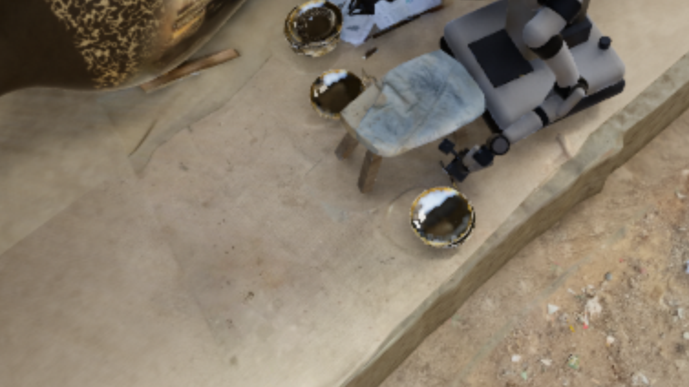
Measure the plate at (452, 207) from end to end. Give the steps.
Physical size ≈ 20.7 cm
Edge pixels: (419, 237), (462, 194)
Size in the image = √((462 - 419)² + (237 - 194)²) = 61 px
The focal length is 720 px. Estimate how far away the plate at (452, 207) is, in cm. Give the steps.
Distance = focal length · physical size / size in the image = 720 · 20.7 / 61 = 244.3 cm
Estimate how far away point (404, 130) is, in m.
2.273
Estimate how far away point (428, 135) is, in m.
2.289
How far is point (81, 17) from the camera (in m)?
2.342
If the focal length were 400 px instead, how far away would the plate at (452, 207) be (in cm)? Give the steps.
Distance = focal length · physical size / size in the image = 400 · 20.7 / 61 = 135.7 cm
